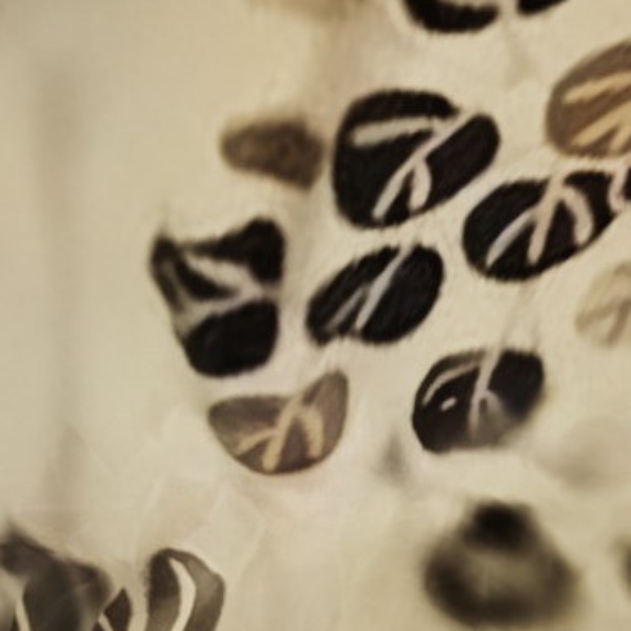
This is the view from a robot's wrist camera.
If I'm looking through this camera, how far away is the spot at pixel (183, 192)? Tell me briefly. I'd say 2.8 in.
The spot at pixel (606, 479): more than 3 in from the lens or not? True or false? true
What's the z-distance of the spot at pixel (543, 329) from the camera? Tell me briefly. 3.9 in or so.
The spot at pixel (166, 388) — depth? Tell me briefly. That's 3.1 in.
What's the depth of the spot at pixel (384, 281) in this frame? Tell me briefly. It's roughly 3.4 in from the lens.
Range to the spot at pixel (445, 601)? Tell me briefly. About 3.9 in.
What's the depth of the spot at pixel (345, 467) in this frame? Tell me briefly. Roughly 3.7 in.
